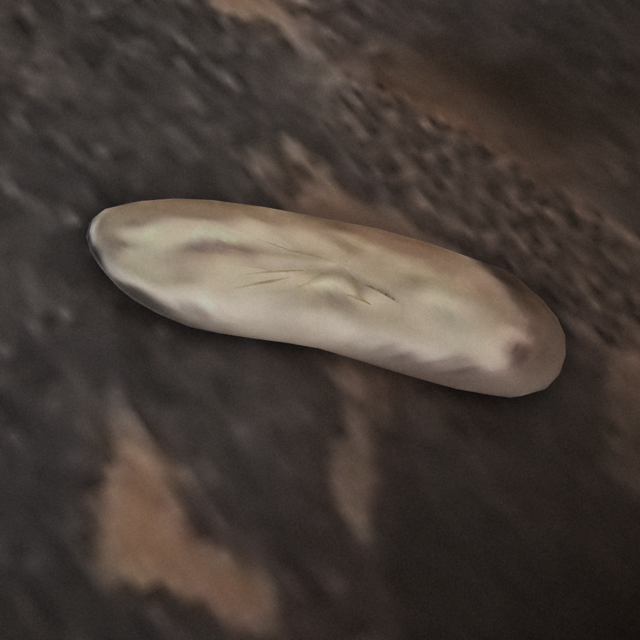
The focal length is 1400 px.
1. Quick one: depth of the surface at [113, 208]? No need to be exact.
Relative to the camera, the surface at [113, 208] sits at a depth of 0.32 metres.
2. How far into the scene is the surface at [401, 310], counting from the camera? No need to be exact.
In camera coordinates, the surface at [401, 310] has a depth of 0.32 metres.
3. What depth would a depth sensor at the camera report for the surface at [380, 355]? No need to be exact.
From the viewpoint of this photo, the surface at [380, 355] is 0.33 metres away.
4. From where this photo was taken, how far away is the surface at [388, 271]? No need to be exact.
The camera is separated from the surface at [388, 271] by 0.33 metres.
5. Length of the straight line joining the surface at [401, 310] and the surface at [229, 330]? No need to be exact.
Straight-line distance, the surface at [401, 310] to the surface at [229, 330]: 0.04 metres.
